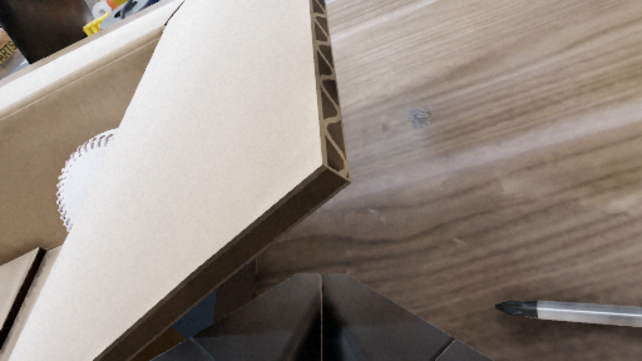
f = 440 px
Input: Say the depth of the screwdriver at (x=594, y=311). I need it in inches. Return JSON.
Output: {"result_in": 5.5}
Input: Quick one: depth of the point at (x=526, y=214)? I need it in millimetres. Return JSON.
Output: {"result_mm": 185}
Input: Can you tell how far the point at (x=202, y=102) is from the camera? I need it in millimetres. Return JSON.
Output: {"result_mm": 65}
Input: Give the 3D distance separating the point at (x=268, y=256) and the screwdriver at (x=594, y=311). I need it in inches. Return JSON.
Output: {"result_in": 5.8}
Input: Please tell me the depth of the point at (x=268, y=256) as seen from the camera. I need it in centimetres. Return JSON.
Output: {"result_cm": 23.2}
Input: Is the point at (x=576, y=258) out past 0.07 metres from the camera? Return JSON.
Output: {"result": true}
